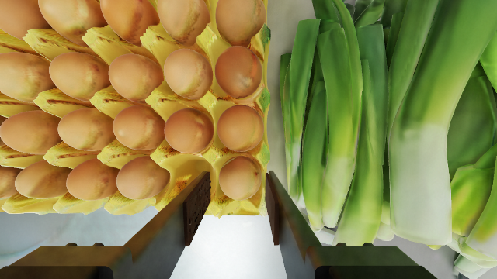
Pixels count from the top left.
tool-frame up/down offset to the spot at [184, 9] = Up by 14.0 cm.
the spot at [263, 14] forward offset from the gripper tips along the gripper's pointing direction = 1.6 cm.
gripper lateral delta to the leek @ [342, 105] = Right by 9.3 cm.
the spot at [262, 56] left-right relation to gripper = Right.
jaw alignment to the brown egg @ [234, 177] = Left by 0.4 cm, up by 0.5 cm.
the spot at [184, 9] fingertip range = 14.6 cm.
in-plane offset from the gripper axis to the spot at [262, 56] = Right by 2.1 cm, up by 11.1 cm.
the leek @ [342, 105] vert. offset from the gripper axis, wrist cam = Up by 6.8 cm.
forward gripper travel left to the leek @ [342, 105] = 2.0 cm.
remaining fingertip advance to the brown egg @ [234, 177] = 0.8 cm.
